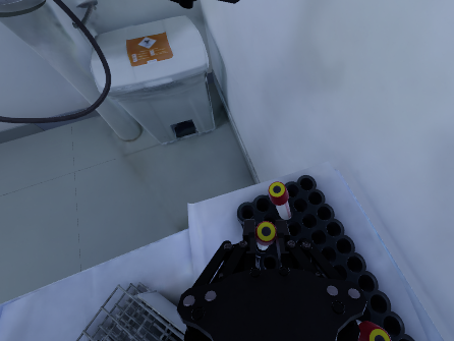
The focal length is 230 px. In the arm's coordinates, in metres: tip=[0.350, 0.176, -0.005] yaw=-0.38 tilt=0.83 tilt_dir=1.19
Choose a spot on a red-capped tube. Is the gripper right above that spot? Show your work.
Red-capped tube: at (278, 199)
Spot straight below the gripper: (262, 234)
Offset right in the picture: about 0.012 m
Offset up in the picture: about 0.020 m
Picture right, in the arm's axes = (cos(yaw), sin(yaw)) = (cos(-0.38), sin(-0.38)) = (0.929, -0.371)
Picture up, in the arm's axes = (-sin(yaw), cos(yaw)) = (0.371, 0.929)
Move = offset right * picture right + offset up * picture up = 0.012 * (0.929, -0.371) + 0.020 * (0.371, 0.929) = (0.019, 0.014) m
Target = tip + move = (0.350, 0.176) + (0.019, 0.014) = (0.369, 0.190) m
Distance to move = sqrt(0.019^2 + 0.014^2) = 0.024 m
Lined up (within 0.02 m)? 0.024 >= 0.02, so no
